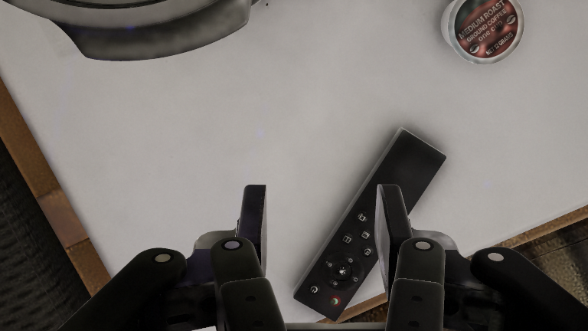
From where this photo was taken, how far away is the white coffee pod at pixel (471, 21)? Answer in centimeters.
About 43.2 cm.
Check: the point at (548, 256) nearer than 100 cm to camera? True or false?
true
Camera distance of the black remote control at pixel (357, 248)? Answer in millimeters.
Close to 496 mm.
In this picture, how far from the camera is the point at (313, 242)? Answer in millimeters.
I'd estimate 511 mm.
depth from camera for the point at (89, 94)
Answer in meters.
The point at (89, 94) sits about 0.482 m away.
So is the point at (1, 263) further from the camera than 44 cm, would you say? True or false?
true
